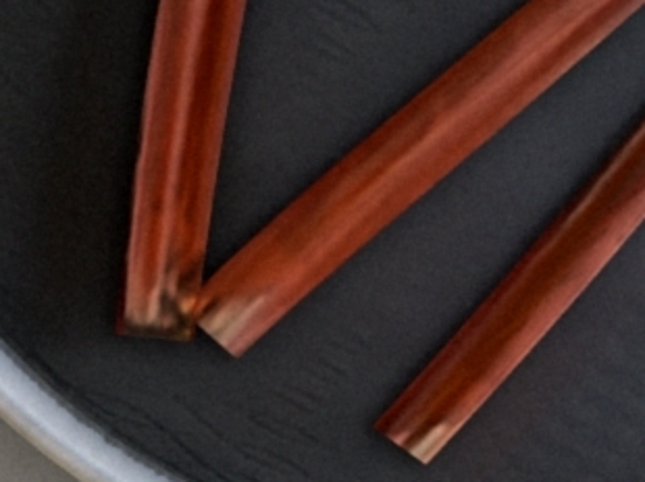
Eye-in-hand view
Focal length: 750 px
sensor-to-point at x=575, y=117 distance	20 centimetres
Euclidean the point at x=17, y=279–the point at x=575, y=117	16 centimetres
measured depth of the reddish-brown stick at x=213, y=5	18 centimetres
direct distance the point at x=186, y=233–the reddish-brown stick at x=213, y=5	6 centimetres
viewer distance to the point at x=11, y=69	18 centimetres
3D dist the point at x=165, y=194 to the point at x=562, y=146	11 centimetres
